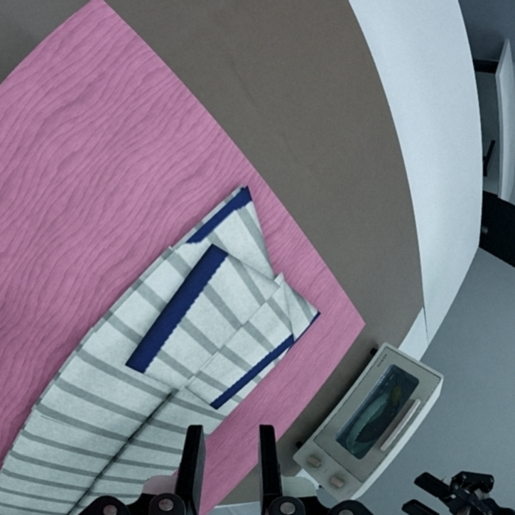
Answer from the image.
pixel (353, 110)/pixel (186, 398) closer to jaws	pixel (186, 398)
pixel (459, 476) position wrt fingertips	right 24 cm, down 17 cm and forward 5 cm
the striped shirt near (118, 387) approach depth from the fingertips	6 cm
end effector lateral offset to the striped shirt	left 8 cm
